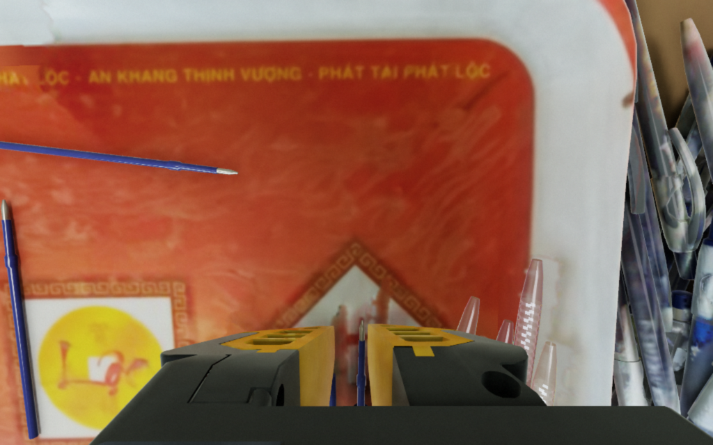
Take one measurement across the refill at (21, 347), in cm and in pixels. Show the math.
True span ≈ 10.8 cm
Edge pixels: (3, 199), (33, 438)
Span in the image = √((33 - 3)² + (438 - 199)²) = 241 px
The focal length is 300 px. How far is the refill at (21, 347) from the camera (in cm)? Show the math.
Depth = focal length · true span / span in the image = 300 · 10.8 / 241 = 13.4 cm
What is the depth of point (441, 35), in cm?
11.9
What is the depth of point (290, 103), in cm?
12.3
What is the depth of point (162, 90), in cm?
12.3
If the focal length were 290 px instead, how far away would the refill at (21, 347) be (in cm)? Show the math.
Depth = focal length · true span / span in the image = 290 · 10.8 / 241 = 13.0 cm
